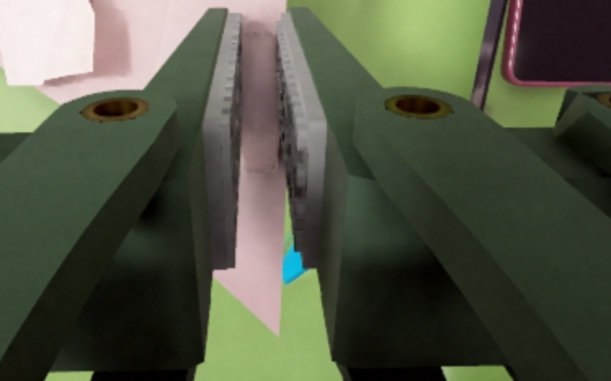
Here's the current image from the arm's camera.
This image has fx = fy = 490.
Compare pixel (221,165) with pixel (298,26): which one is closer to the camera? Answer in a sentence.
Pixel (221,165) sits closer.

What margin of depth does pixel (240,273) have over pixel (469,363)? Answer in a sentence.
Pixel (240,273) sits 8.4 cm further back.

Pixel (240,273) is how far from pixel (146,286)? Answer in a sentence.
The distance is about 9.4 cm.

How far back from the lens is pixel (389,316)? Tell me briefly.
Roughly 5.1 cm from the viewpoint.

Length of the straight line joining pixel (469,363) and pixel (298,26)? Tell me briefly.
About 6.7 cm.

